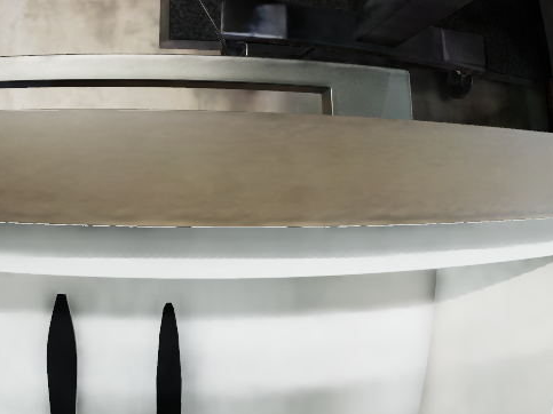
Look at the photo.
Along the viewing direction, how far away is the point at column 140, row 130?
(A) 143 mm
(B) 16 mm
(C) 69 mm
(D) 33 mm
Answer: C
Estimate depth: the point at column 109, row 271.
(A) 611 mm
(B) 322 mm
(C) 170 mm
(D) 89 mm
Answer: D
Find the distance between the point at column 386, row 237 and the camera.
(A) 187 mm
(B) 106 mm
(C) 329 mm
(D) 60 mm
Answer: B
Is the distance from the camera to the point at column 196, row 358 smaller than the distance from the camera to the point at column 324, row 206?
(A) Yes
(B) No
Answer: B
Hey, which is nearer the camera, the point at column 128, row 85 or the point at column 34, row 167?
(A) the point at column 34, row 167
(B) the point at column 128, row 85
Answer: A
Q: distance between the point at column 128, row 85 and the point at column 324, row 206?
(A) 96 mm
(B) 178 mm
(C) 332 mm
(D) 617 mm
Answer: A
